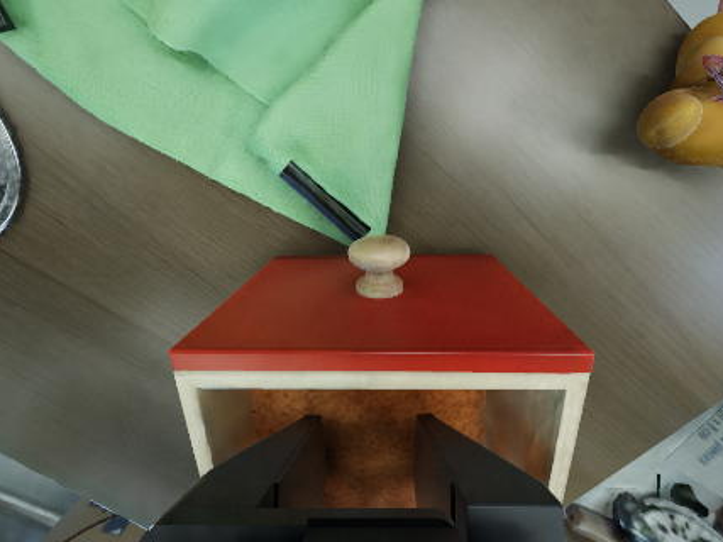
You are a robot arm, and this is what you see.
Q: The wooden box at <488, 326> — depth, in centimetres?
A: 9.6 cm
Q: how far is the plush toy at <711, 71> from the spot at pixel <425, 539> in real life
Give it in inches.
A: 6.5 in
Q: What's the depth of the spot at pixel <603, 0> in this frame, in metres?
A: 0.133 m
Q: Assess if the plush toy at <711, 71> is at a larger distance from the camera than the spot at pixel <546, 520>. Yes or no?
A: Yes
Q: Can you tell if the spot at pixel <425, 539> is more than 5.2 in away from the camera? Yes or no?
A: No
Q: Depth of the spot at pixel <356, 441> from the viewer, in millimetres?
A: 123 mm
